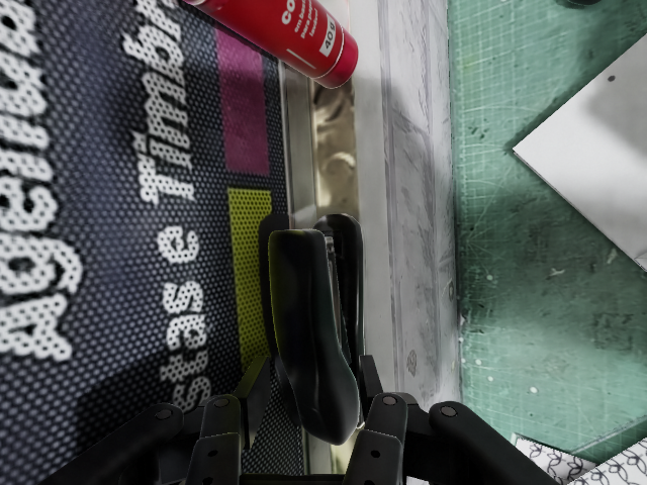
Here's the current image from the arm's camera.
- the black stapler near 303,293 further from lens than the spot at pixel 336,315
- Nope
- Does the camera see the spot at pixel 602,224 from a shorter distance than the spot at pixel 449,433?
- Nope
- Which sits in front relative to the camera, the spot at pixel 504,22 or the spot at pixel 335,63?
- I'd say the spot at pixel 335,63.
- So how far away from us is the spot at pixel 331,373 in this picture?
- Estimated at 148 millimeters.
- Straight-line distance, the black stapler near 303,293 to the spot at pixel 331,373?
- About 45 millimeters, straight-line.
- Distance from the spot at pixel 336,315 to the spot at pixel 318,366?
- Around 28 millimeters, point to point.
